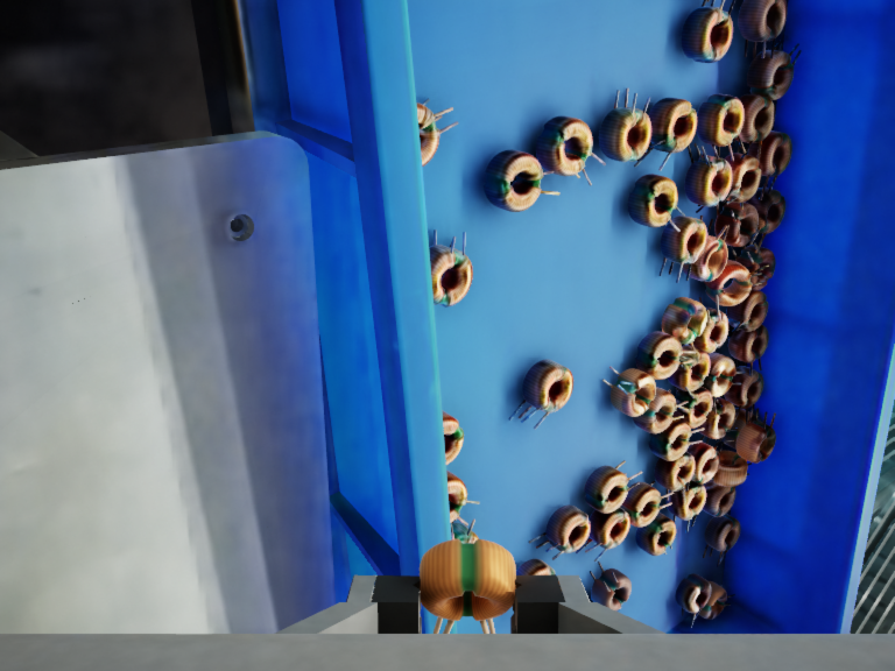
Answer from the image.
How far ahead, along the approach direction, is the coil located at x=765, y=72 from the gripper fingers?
Around 213 millimeters.
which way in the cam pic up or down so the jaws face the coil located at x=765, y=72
Up.
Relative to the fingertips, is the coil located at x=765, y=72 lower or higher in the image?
Higher.
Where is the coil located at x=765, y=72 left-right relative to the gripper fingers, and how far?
Right by 137 millimeters.
